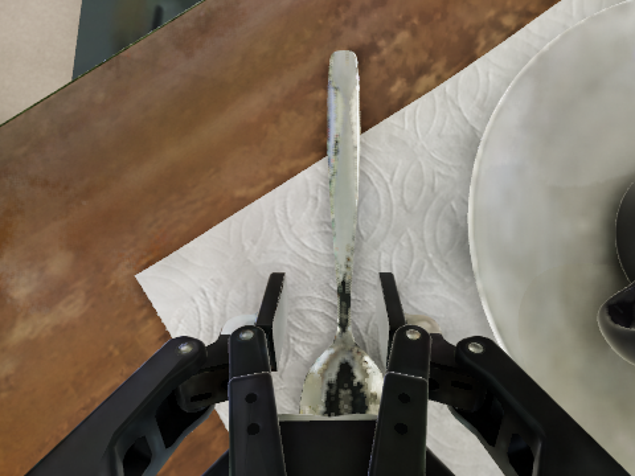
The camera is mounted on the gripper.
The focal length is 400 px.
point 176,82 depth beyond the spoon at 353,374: 3 centimeters
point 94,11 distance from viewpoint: 112 centimeters
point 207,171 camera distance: 20 centimeters
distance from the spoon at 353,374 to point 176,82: 17 centimeters
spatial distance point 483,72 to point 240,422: 19 centimeters
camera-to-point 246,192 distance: 20 centimeters
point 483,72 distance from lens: 20 centimeters
